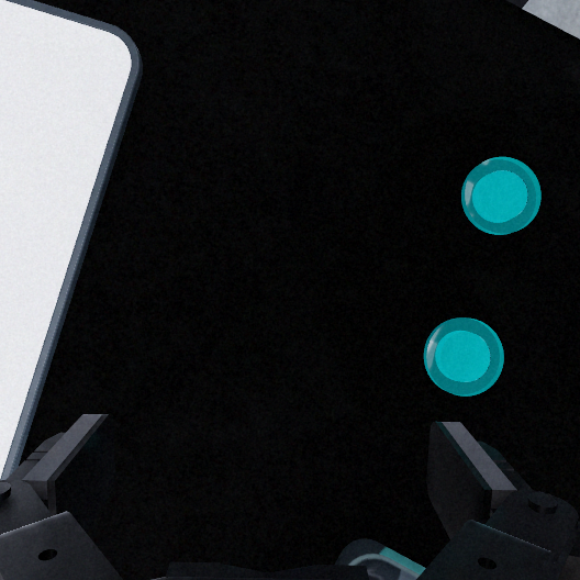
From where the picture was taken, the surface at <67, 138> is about 19.0 centimeters away.
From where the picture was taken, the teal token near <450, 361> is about 19.2 centimeters away.
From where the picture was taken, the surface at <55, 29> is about 19.1 centimeters away.
